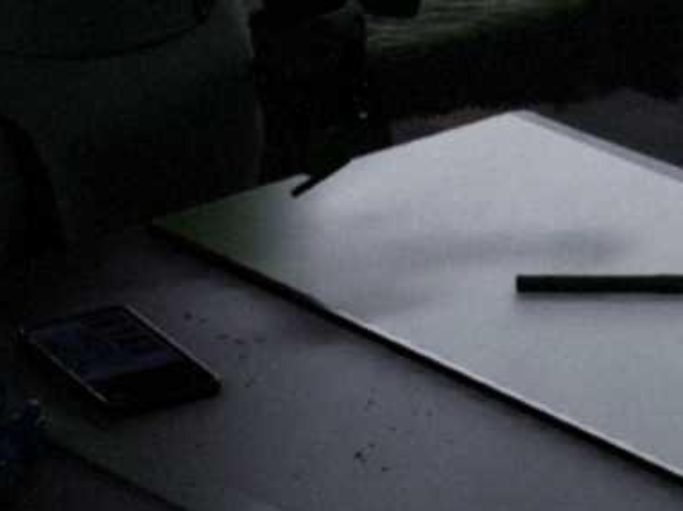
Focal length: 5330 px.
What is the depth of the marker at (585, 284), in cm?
346.4
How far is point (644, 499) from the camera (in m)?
3.15
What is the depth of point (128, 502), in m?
3.21
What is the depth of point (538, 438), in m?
3.25
